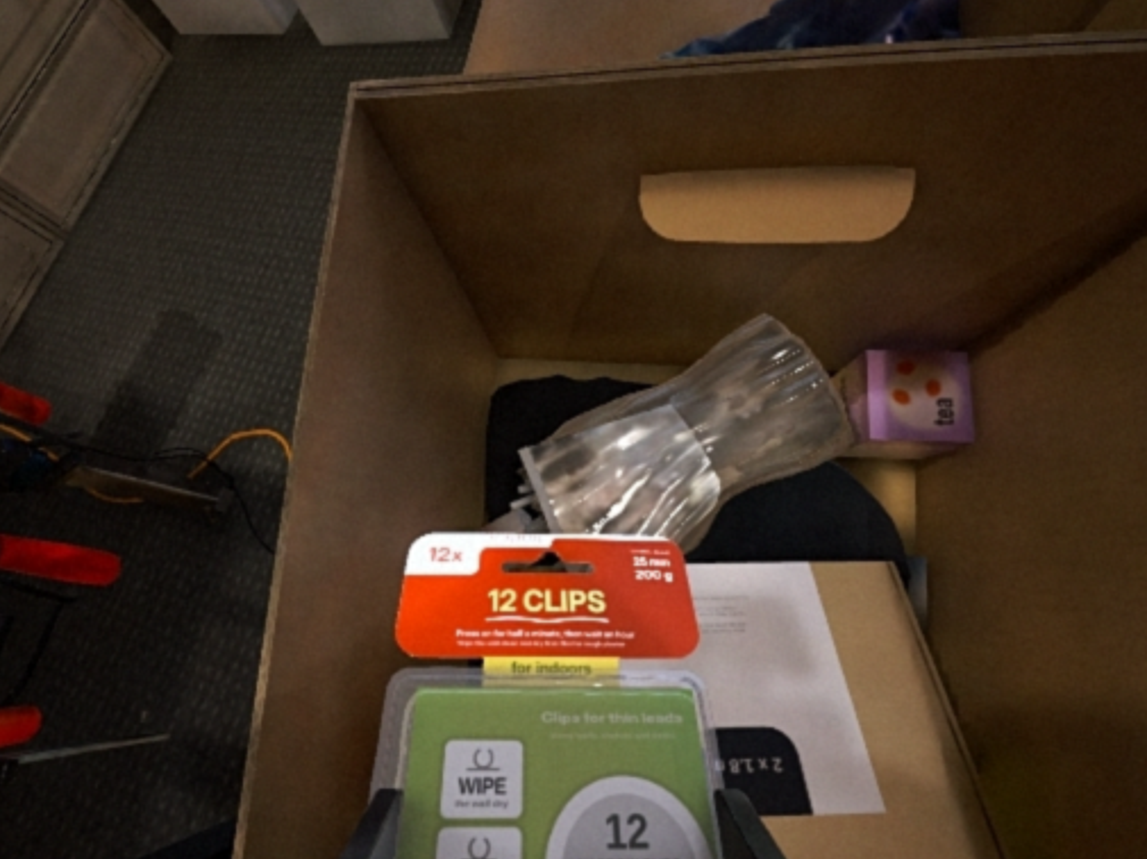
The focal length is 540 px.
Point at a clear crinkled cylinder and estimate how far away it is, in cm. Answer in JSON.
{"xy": [716, 448], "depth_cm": 30.3}
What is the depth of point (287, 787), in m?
0.172
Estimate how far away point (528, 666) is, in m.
0.169
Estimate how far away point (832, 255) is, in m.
0.269
